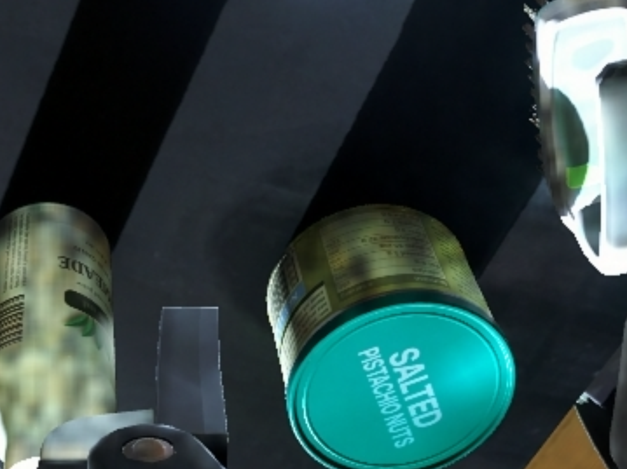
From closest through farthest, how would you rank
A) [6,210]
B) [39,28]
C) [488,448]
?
[39,28] → [6,210] → [488,448]

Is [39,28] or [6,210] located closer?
[39,28]

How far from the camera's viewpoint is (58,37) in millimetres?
443

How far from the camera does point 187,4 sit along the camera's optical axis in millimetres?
445

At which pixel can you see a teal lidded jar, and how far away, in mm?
(339, 257), 479 mm

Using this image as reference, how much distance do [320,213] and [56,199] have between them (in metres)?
0.103

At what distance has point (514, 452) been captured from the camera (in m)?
0.590

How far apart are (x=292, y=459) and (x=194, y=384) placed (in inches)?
17.19

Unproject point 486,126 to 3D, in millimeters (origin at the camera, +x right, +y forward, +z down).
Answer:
(67, 492, -42)

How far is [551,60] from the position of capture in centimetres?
44.7

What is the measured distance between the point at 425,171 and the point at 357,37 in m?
0.066

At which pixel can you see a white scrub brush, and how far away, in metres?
[612, 126], 0.423 metres

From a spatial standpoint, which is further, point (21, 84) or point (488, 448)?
point (488, 448)

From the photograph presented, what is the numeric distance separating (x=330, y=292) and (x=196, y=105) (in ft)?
0.279

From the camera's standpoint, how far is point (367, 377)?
464 mm

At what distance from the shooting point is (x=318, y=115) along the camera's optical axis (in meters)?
0.477

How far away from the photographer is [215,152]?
1.570ft

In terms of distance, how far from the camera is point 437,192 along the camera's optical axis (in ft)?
1.656

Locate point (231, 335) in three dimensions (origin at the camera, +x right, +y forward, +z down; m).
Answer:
(-0.034, 0.527, 0.042)
